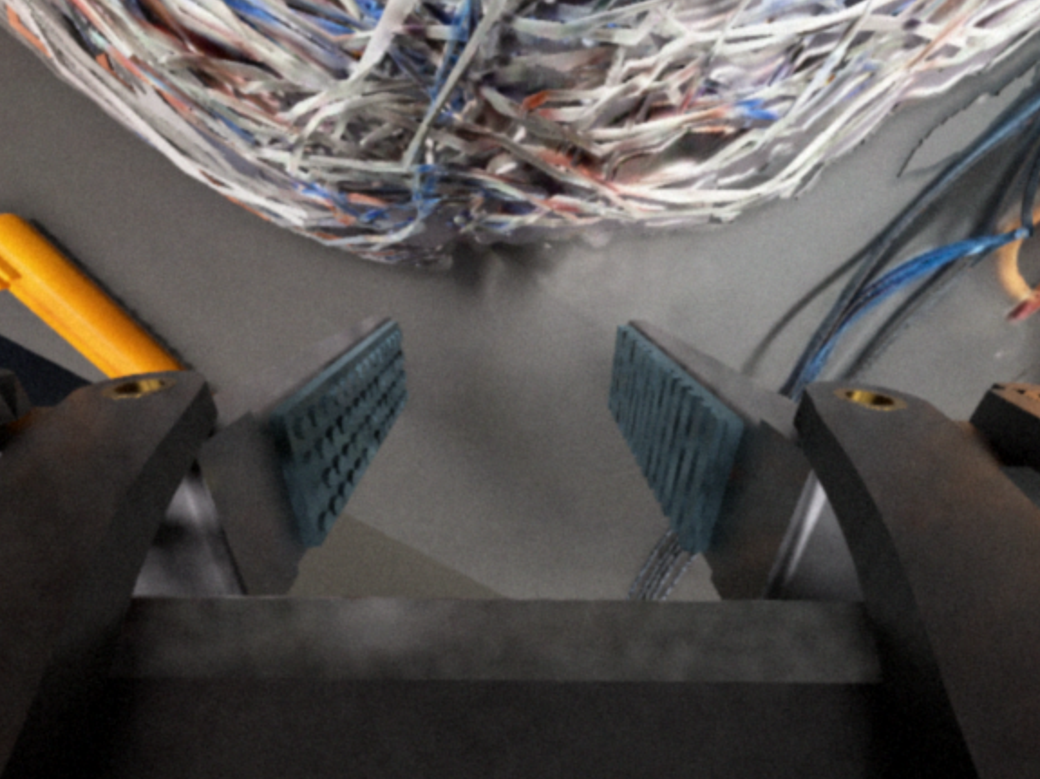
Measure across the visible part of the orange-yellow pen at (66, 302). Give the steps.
Actual span ≈ 2.3 cm
Edges: (48, 324), (88, 277)
Span in the image = √((88 − 48)² + (324 − 277)²) = 62 px
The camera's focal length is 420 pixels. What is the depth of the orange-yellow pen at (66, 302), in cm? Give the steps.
Distance = focal length × actual span / span in the image = 420 × 2.3 / 62 = 15.6 cm
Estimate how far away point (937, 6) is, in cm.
9.9
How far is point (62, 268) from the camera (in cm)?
16.0
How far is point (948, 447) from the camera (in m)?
0.033
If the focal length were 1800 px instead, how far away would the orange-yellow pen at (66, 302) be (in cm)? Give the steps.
Distance = focal length × actual span / span in the image = 1800 × 2.3 / 62 = 66.8 cm
